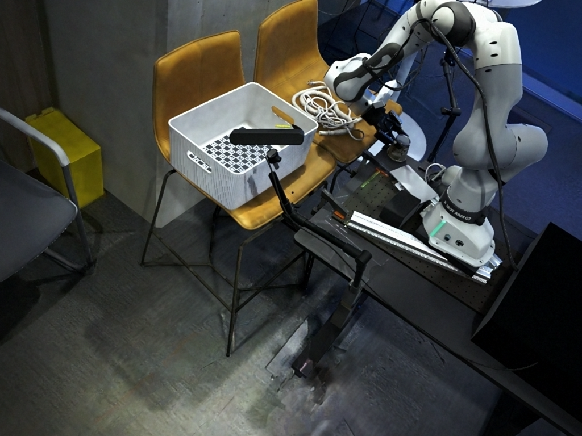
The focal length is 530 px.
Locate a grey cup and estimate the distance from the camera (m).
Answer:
(402, 154), 1.815 m

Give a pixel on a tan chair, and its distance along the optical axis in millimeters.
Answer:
(219, 72), 1746 millimeters

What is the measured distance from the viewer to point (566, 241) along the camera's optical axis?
1.59m

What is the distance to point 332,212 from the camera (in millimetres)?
1636

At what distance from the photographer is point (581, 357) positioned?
1325 mm

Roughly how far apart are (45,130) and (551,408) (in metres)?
2.06

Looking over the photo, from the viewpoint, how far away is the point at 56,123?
223.7 cm

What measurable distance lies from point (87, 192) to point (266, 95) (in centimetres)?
103.5

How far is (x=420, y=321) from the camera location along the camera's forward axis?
144.2cm

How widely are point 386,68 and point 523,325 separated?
78.9 centimetres

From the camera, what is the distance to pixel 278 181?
125.3cm

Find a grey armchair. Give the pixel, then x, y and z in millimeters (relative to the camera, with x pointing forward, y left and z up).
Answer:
(28, 235), at (1680, 828, -56)

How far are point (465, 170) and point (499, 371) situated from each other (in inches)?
21.10

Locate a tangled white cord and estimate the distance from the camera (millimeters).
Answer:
(321, 109), 1957 millimeters

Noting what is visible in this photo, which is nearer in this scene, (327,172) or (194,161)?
(194,161)

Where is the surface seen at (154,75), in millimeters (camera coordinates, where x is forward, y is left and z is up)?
(1532, 391, 411)

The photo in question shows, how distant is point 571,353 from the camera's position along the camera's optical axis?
132.7cm

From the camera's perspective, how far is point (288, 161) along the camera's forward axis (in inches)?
64.31

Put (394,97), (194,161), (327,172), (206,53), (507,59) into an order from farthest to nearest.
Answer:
(394,97)
(327,172)
(206,53)
(194,161)
(507,59)

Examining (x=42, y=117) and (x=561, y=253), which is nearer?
(x=561, y=253)

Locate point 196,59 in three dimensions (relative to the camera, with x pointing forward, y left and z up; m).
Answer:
(1.637, 0.289, 0.487)
